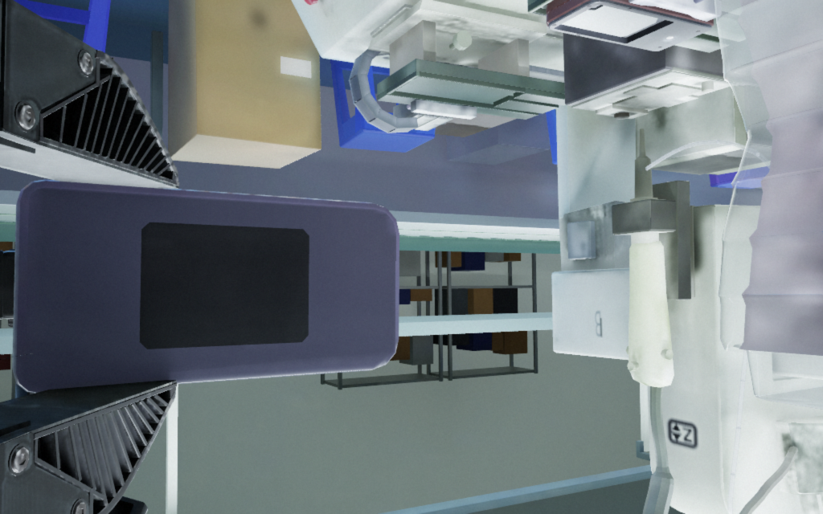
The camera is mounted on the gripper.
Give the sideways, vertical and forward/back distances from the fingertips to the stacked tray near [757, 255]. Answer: right by 182 mm, then up by 9 mm, then forward by 43 mm
